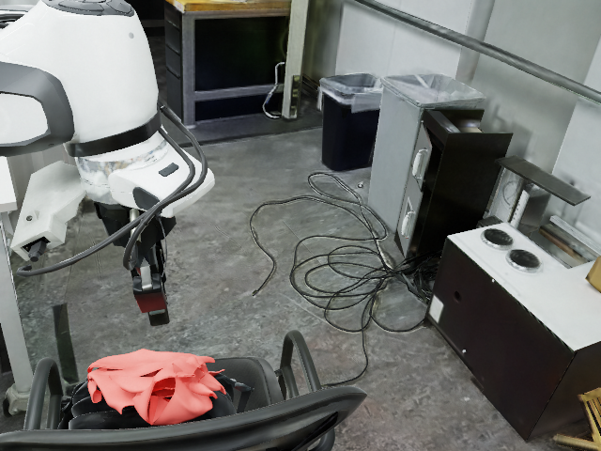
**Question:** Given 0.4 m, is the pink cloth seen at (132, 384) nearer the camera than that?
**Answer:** No

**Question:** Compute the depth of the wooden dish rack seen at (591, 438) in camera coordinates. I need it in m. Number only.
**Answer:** 1.83

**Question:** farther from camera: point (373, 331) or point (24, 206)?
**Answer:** point (373, 331)

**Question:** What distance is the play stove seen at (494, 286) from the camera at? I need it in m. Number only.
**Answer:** 1.92

